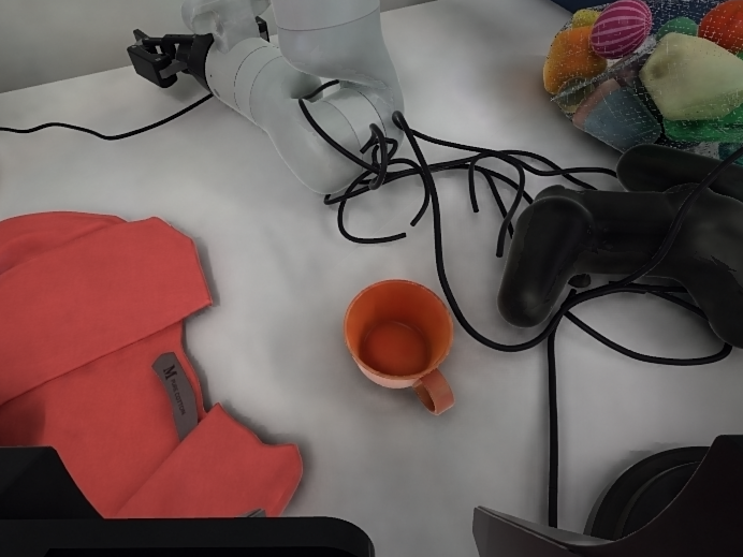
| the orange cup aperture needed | 0.054 metres |
